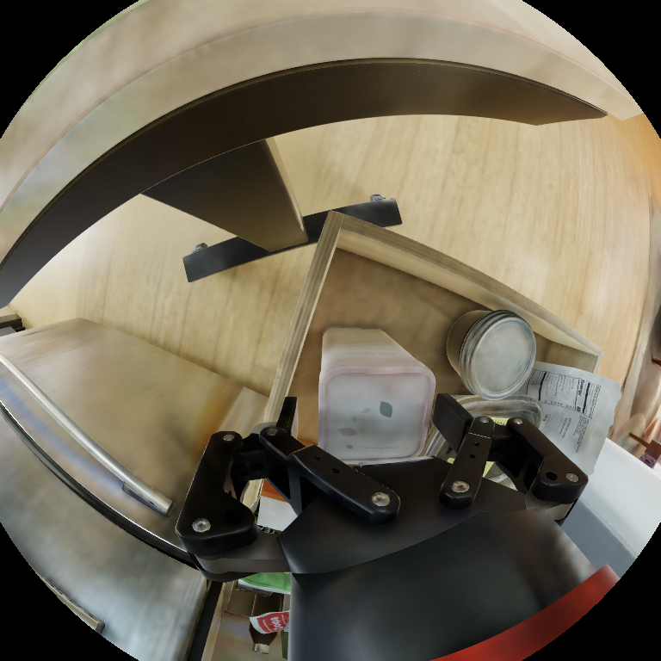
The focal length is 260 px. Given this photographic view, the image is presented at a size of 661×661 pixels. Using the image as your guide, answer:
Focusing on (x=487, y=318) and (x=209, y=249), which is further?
(x=209, y=249)

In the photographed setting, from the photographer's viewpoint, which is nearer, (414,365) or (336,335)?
(414,365)

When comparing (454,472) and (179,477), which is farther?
(179,477)

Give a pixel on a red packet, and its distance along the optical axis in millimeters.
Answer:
(279, 620), 177 millimeters

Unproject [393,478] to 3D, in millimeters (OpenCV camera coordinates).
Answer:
(22, 51, 79)

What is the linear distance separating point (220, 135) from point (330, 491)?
0.146 meters

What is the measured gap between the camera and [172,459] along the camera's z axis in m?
0.391

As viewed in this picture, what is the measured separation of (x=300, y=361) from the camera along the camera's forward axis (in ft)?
0.875

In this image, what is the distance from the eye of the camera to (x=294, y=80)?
66 millimetres

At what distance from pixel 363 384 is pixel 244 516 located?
0.306ft

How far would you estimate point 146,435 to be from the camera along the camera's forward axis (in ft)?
1.332

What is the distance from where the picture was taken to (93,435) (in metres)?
0.317

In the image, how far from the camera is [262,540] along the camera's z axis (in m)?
0.058

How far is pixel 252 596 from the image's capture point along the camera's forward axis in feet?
1.063

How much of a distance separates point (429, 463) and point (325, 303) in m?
0.192

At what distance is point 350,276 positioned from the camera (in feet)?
0.828

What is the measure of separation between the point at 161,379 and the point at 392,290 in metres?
0.655

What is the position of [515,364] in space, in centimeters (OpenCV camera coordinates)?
(17.7, 3.3, 20.8)
